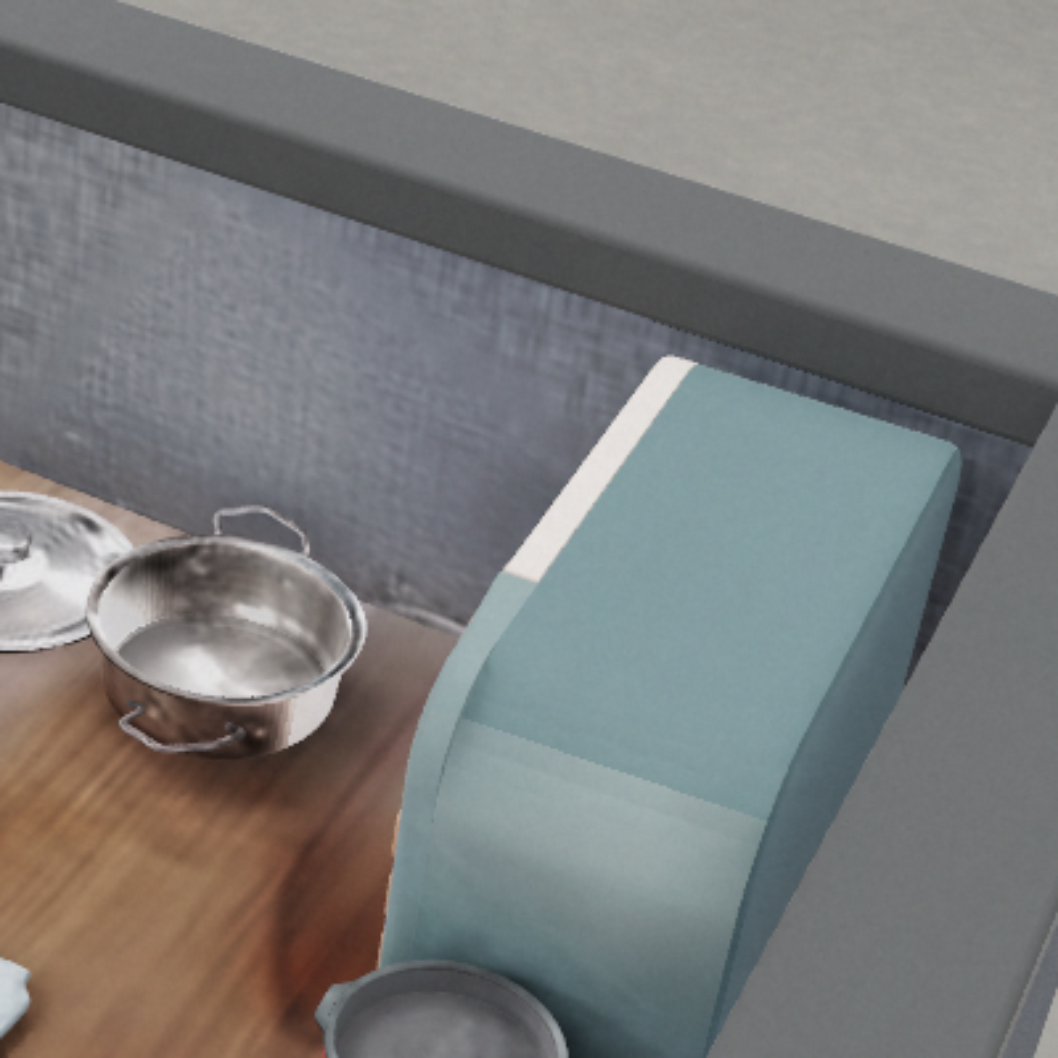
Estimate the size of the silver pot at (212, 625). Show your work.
Physical size ~ 9.1 cm
Edges: (105, 695), (346, 585)
Apparent size = sqrt((346 - 105)**2 + (695 - 585)**2) = 265 px
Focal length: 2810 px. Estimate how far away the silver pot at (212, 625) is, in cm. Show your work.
Distance from the camera = focal length * physical size / apparent size = 2810 * 9.1 / 265 = 96.5 cm
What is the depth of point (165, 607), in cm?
97.8
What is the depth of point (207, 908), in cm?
86.6
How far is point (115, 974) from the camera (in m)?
0.84
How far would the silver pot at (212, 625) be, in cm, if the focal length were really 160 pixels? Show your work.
Distance from the camera = focal length * physical size / apparent size = 160 * 9.1 / 265 = 5.5 cm
